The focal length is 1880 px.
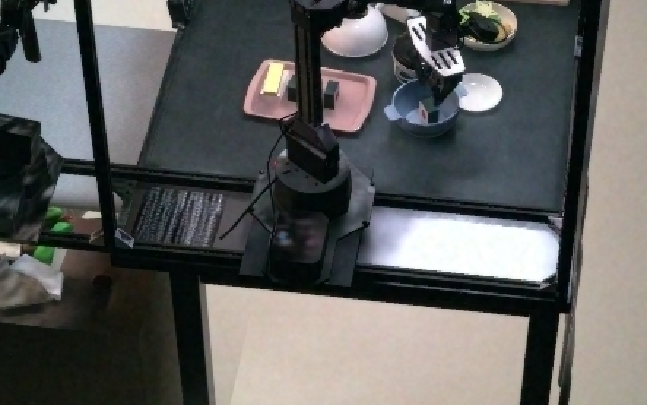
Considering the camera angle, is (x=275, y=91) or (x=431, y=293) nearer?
(x=431, y=293)

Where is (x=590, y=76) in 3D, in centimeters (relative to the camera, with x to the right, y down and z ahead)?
(38.4, -18.1, 269.3)

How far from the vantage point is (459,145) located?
129.70 inches

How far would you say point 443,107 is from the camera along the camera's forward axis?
10.973 ft

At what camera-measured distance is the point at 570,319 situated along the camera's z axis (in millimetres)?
3353

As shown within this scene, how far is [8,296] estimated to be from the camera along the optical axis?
3.23 meters

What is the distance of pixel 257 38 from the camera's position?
3491 mm

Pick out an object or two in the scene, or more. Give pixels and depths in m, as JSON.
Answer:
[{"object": "bag", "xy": [0, 293], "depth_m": 3.238}, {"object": "yellow toy omelette sushi", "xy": [276, 88], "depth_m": 3.348}]

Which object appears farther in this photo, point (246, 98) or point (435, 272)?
point (246, 98)

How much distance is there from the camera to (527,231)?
315.4 cm

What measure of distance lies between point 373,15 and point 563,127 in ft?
1.34

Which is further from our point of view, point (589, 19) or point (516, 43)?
point (516, 43)

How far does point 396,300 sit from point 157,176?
1.523 ft

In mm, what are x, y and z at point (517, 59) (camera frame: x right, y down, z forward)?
(357, -263, 3446)

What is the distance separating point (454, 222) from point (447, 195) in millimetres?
64

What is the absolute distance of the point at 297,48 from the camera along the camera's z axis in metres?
2.92

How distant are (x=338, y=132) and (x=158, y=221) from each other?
37.0cm

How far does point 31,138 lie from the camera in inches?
122.13
